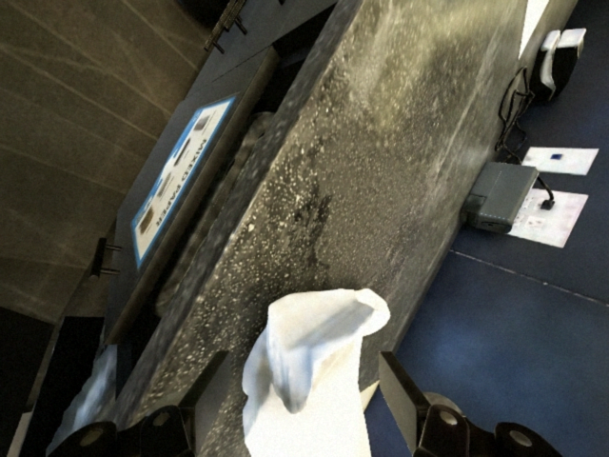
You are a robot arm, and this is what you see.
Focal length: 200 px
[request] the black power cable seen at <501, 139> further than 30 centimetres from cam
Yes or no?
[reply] yes
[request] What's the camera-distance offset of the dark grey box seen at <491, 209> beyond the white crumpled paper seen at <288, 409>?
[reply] The range offset of the dark grey box seen at <491, 209> beyond the white crumpled paper seen at <288, 409> is 37.7 centimetres.
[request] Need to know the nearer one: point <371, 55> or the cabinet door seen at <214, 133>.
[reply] Of the two, point <371, 55> and the cabinet door seen at <214, 133>, the one nearest the camera is point <371, 55>.
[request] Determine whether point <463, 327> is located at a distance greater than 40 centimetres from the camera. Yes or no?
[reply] yes
